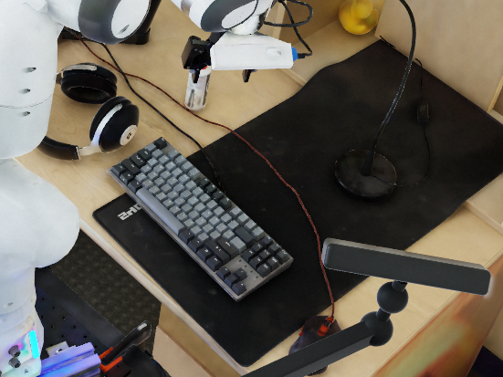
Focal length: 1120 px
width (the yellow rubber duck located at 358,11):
0.08 metres.
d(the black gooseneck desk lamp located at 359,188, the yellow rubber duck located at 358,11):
0.46 metres.
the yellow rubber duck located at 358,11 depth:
2.35 metres.
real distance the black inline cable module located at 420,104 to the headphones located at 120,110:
0.62 metres.
